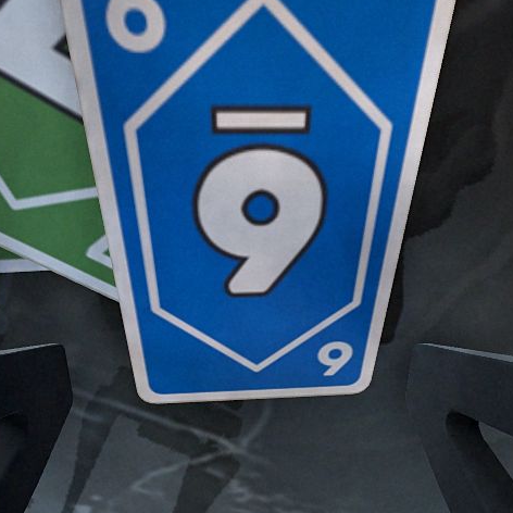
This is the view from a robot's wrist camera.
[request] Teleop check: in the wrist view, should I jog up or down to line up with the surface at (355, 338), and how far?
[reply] 0.005 m up
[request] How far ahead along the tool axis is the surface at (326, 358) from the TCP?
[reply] 0.007 m
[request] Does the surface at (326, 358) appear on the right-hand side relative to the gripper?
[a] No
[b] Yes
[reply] b
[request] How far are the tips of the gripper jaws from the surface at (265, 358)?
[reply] 0.008 m
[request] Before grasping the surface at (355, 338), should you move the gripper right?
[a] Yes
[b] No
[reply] a
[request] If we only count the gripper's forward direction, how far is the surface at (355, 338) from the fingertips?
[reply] 0.006 m
